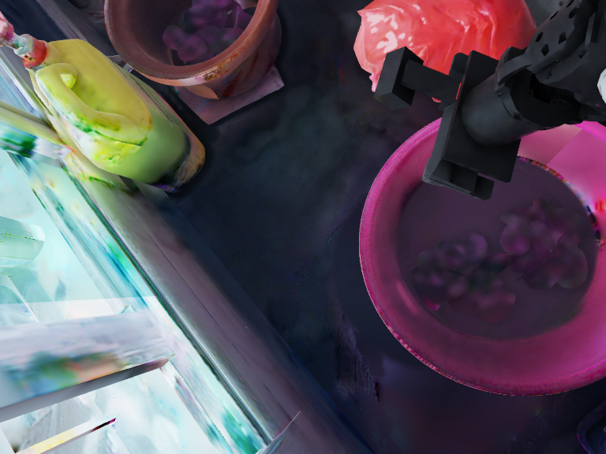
The scene depth at the yellow plastic jug located at (149, 135) is 0.561 metres.
The flat purplish-brown square located at (209, 106) is at a depth of 0.734 metres.
The distance from the yellow plastic jug located at (149, 135) to pixel (177, 9) is 0.303 metres.
The flat purplish-brown square located at (209, 106) and pixel (410, 287) are 0.443 metres apart.
